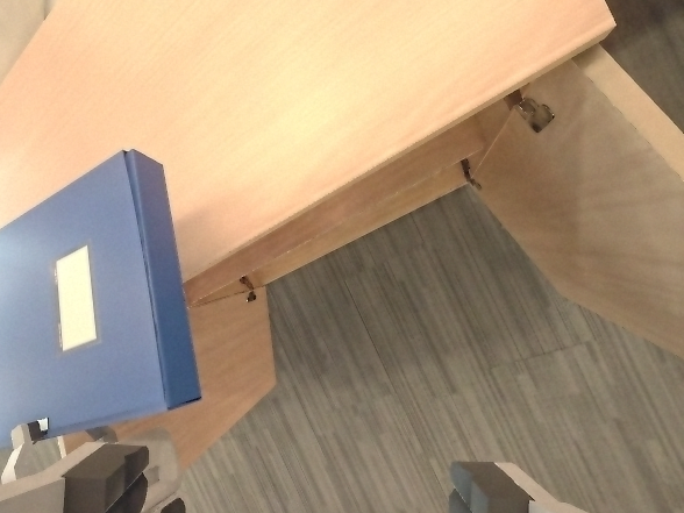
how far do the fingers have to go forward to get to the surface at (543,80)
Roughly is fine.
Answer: 22 cm.
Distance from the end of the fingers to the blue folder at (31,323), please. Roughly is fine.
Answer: 36 cm.
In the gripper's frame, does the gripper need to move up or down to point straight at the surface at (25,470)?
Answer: Down.
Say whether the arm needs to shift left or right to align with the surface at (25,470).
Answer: Left.
